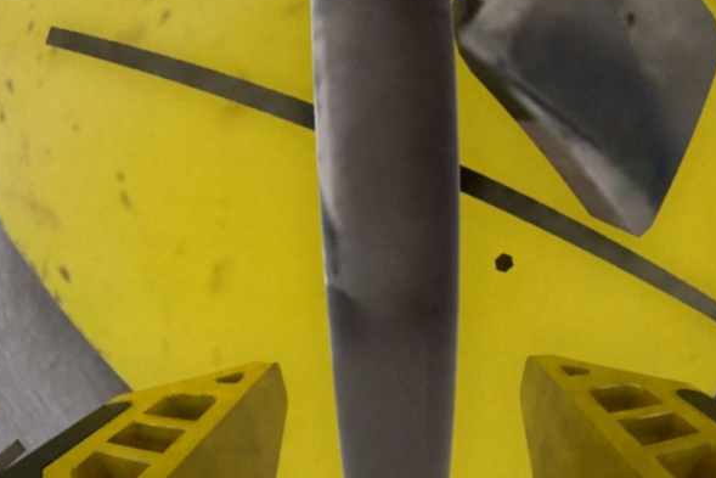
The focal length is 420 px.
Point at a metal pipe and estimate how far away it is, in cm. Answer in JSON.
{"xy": [383, 121], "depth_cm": 7.2}
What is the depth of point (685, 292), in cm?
10.8
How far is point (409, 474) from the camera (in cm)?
9.1
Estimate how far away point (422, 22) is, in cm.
6.9
